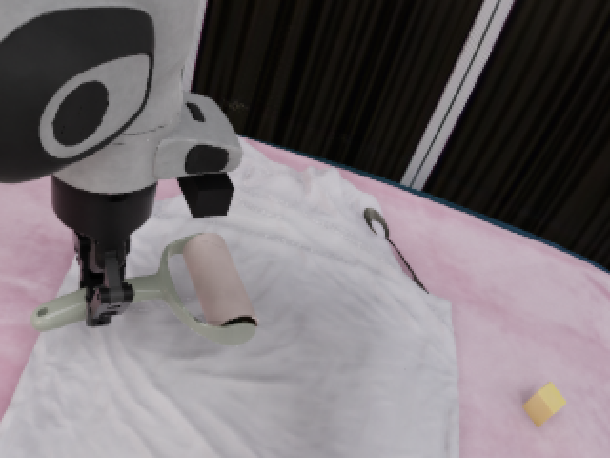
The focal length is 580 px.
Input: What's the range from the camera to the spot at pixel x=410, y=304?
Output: 695 millimeters
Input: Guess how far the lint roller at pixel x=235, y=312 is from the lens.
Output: 496 millimeters
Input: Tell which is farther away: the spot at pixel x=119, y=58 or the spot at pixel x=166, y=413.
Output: The spot at pixel x=166, y=413
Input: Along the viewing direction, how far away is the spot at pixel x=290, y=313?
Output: 625 millimeters
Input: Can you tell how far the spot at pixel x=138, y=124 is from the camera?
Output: 317 millimeters
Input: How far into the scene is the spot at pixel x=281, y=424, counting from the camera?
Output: 524 millimeters
